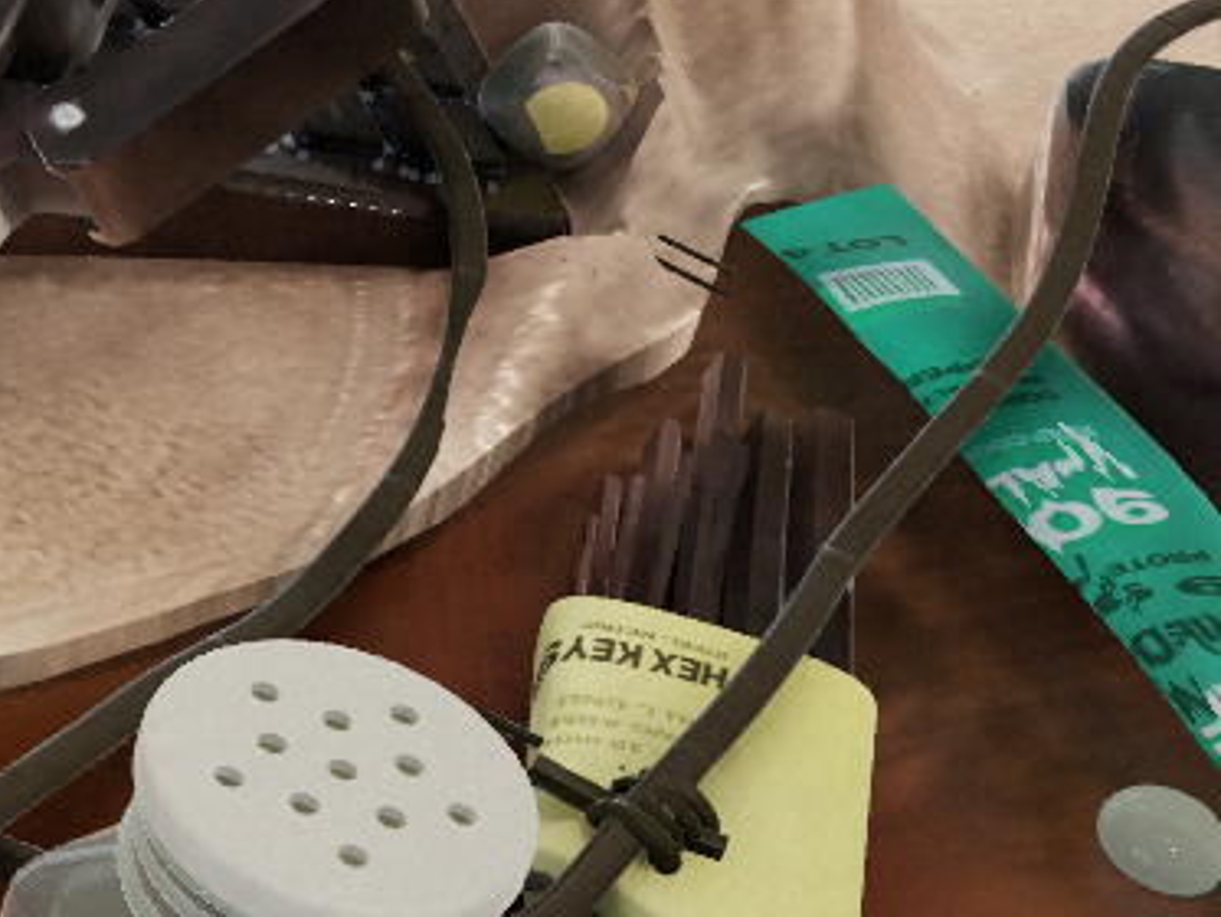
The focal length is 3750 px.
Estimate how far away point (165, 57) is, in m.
0.514
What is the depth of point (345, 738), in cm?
35.5
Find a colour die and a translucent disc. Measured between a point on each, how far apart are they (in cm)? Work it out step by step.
Colour die: at (545, 103), depth ≈ 63.7 cm
Translucent disc: at (1160, 836), depth ≈ 53.5 cm
Gap across the image ≈ 13.1 cm
Depth gap = 63.7 - 53.5 = 10.2 cm
Distance = √(gap across the image² + depth gap²) = √(13.1² + 10.2²) = 16.6 cm
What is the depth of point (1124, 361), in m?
0.622
